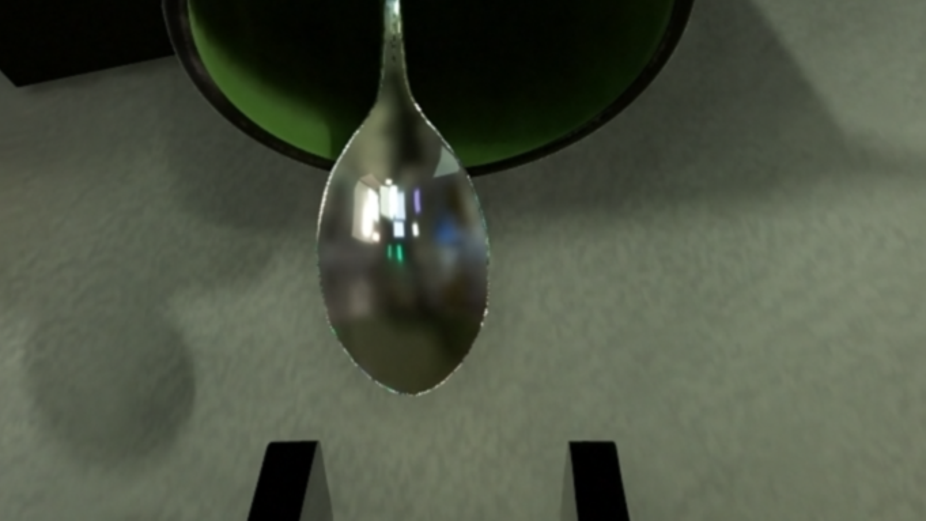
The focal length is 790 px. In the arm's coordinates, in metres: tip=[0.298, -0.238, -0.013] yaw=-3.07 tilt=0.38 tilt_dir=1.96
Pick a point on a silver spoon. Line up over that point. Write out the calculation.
Silver spoon: at (409, 275)
Going straight down, the gripper lands at: (411, 146)
Offset right in the picture ~ -0.003 m
Offset up in the picture ~ -0.012 m
Picture right, in the arm's axes = (cos(yaw), sin(yaw)) = (cos(-3.07), sin(-3.07)) = (-0.997, -0.072)
Picture up, in the arm's axes = (-sin(yaw), cos(yaw)) = (0.072, -0.997)
Move = offset right * picture right + offset up * picture up = -0.003 * (-0.997, -0.072) + (-0.012) * (0.072, -0.997) = (0.002, 0.012) m
New position = tip + move = (0.298, -0.238) + (0.002, 0.012) = (0.300, -0.226) m
Distance to move = sqrt(0.002**2 + 0.012**2) = 0.012 m
Lined up already (within 0.02 m)? 0.012 < 0.02, so yes
